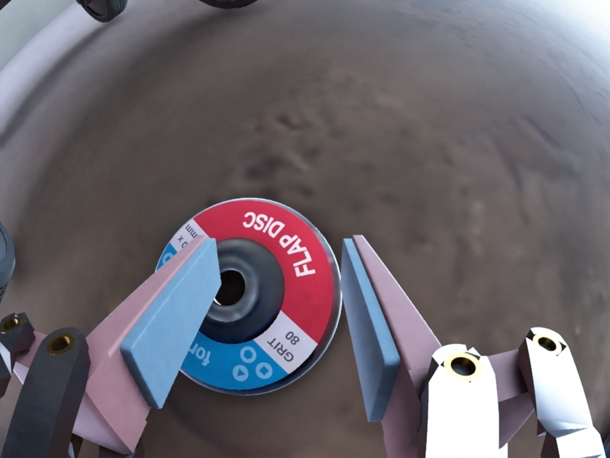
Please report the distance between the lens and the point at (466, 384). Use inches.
1 inch

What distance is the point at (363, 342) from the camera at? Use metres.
0.06 metres

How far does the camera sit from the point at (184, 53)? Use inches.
9 inches

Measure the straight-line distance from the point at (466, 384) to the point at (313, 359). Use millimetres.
82 millimetres

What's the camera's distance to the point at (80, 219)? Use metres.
0.16 metres

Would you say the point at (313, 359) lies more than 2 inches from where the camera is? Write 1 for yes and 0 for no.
1

